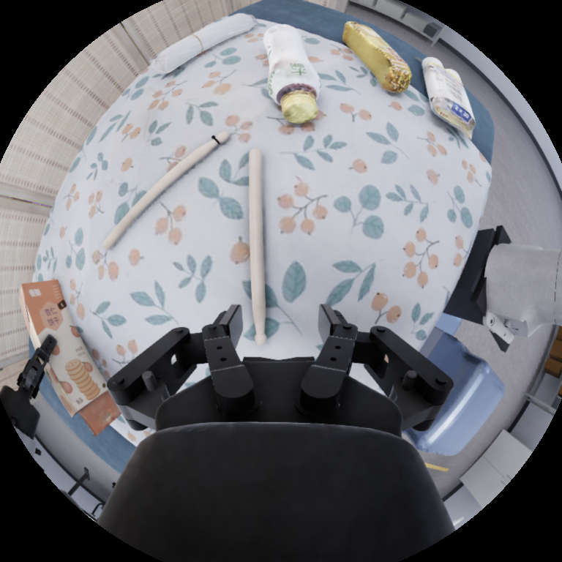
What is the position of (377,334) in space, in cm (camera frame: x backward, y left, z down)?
(-9.9, -5.0, 2.8)

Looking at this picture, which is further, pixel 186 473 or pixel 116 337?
pixel 116 337

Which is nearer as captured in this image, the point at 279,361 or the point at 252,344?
the point at 279,361

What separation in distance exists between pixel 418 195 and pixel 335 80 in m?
0.230

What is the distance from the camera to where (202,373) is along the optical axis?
25.3 cm

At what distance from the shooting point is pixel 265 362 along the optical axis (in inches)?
3.25

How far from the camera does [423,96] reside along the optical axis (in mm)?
219

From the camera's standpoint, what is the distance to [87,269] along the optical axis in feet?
0.797

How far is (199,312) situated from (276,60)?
0.355 metres

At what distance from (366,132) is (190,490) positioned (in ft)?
1.134

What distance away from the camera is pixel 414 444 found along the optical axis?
0.264 m

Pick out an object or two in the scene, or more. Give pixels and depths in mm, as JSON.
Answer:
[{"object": "golden biscuit pack", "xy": [394, 72], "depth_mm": 172}, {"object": "wooden stick", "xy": [255, 278], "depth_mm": 228}, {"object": "biscuit box", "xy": [101, 410], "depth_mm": 212}, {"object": "white bottle", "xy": [286, 63], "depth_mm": 160}]

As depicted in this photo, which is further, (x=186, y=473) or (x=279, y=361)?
(x=279, y=361)

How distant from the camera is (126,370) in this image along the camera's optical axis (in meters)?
0.066

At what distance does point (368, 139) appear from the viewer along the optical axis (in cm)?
23.0

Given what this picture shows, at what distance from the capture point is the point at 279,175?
235 millimetres

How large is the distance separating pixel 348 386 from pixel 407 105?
0.421 metres

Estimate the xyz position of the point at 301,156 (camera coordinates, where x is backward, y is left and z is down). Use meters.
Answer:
(-0.233, -0.026, -0.157)
